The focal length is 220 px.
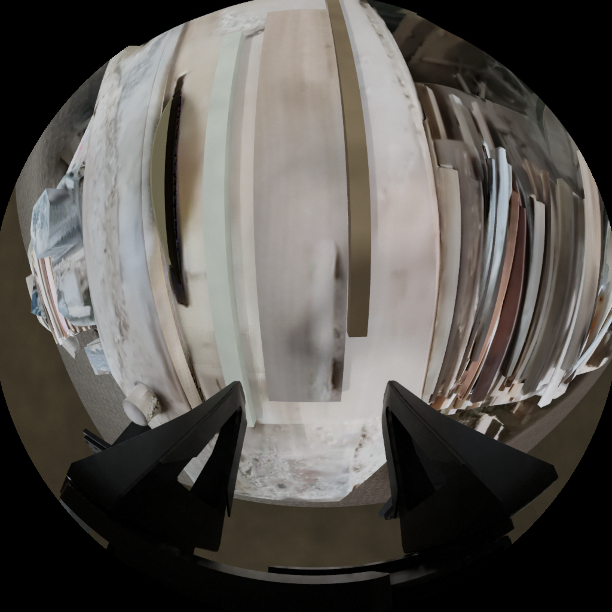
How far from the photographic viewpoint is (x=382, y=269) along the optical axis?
0.404ft

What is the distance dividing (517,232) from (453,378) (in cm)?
21.7

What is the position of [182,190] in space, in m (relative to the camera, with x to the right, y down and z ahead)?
(-0.081, -0.075, 0.112)

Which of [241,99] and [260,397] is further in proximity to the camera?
[260,397]

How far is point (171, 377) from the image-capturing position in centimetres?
13.7

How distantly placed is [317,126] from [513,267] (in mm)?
287

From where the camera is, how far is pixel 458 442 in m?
0.040

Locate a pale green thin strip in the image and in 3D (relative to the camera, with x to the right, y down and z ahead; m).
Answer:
[223, 248], at (-0.046, -0.032, 0.113)

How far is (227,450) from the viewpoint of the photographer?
2.89 inches

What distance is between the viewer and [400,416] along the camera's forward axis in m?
0.070

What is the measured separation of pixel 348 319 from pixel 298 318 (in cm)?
3.0

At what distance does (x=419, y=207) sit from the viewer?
111 millimetres

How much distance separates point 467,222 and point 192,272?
26.7cm

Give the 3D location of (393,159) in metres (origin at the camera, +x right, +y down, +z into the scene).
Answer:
(0.053, -0.089, 0.103)

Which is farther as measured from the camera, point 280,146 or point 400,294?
point 400,294

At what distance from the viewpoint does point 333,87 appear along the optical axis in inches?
3.23

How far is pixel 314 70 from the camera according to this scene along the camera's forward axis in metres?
0.078

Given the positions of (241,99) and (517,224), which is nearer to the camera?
(241,99)

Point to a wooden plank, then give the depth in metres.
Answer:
(303, 186), 0.102 metres
